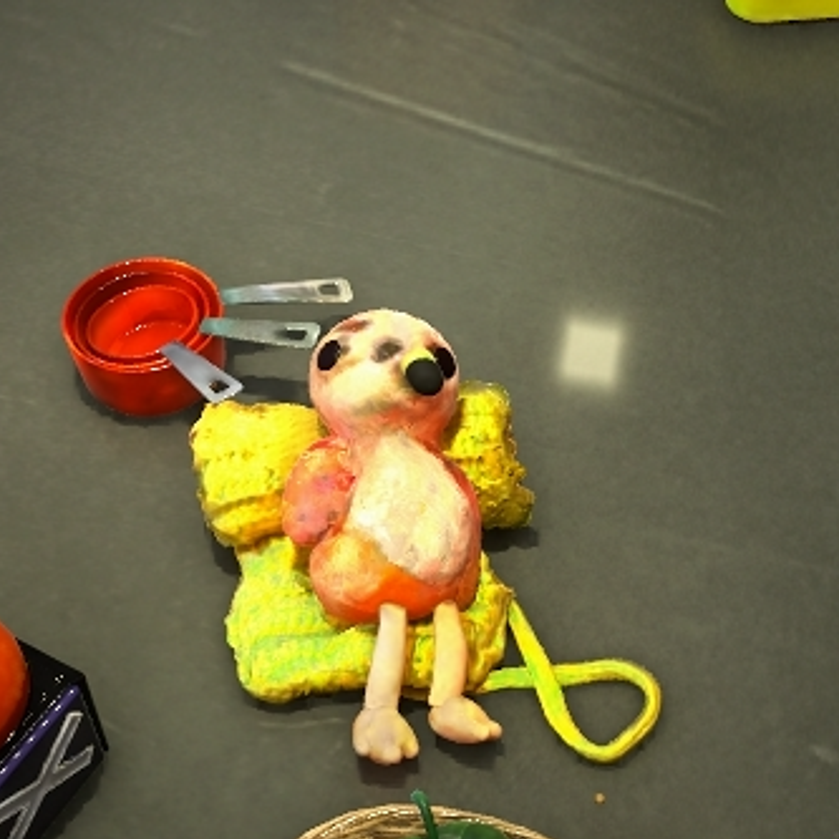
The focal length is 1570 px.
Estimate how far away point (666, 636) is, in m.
0.863
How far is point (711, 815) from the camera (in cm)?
79.8
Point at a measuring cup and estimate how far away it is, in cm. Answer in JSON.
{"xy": [167, 331], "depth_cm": 96.1}
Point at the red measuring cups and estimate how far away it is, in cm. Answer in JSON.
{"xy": [170, 386], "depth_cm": 91.4}
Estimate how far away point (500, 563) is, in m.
0.886
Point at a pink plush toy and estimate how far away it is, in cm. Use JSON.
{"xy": [346, 507], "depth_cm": 81.2}
